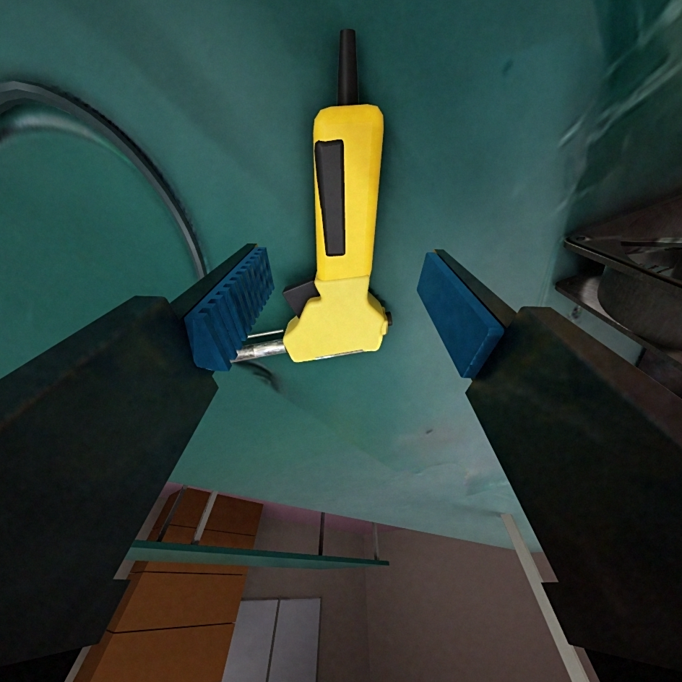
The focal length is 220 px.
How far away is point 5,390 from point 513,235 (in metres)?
0.215

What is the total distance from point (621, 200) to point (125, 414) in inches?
9.98

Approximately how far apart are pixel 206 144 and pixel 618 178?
0.789 ft

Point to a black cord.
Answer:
(3, 101)

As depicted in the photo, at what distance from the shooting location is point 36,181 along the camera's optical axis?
0.140m

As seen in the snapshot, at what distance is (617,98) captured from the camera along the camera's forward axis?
10.9 cm

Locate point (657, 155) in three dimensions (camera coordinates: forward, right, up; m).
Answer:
(0.121, 0.180, 0.103)

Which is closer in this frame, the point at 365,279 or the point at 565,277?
the point at 365,279

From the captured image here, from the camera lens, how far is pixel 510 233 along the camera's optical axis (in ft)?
0.488

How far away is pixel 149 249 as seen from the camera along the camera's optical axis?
0.536 feet

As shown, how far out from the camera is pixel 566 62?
103 mm

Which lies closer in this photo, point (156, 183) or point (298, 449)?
point (156, 183)

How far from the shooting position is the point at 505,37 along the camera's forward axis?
100 mm

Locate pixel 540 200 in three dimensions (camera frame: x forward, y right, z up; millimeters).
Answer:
(136, 127, 87)

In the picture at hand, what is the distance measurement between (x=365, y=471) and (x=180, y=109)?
0.526 meters

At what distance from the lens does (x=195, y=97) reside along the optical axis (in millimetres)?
116

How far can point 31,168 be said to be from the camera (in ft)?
0.447

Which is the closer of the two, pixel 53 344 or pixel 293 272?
pixel 293 272
